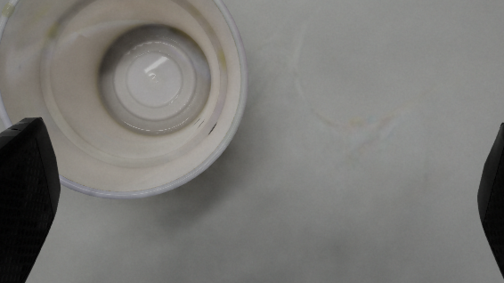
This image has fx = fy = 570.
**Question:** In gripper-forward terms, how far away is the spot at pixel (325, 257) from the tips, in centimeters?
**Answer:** 8.6

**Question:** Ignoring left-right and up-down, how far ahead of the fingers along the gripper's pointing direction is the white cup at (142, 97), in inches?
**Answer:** 4.2

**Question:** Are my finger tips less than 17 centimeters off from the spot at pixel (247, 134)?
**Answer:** Yes

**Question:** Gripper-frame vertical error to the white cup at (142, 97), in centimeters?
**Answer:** down: 4.5

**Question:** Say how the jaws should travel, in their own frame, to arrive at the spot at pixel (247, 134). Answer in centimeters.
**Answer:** left: 1.1 / down: 6.6 / forward: 11.0

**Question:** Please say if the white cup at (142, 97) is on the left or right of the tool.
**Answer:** left

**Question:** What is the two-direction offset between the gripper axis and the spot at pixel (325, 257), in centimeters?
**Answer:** right: 2.4 / down: 11.5

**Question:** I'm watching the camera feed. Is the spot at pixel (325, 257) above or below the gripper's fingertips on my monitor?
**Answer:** Below

